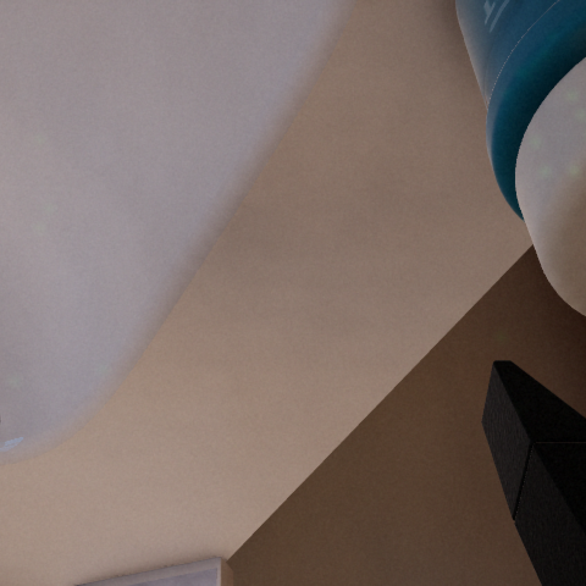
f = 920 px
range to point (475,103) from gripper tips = 13.1 cm
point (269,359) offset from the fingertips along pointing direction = 13.8 cm
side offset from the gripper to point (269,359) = right by 1.3 cm
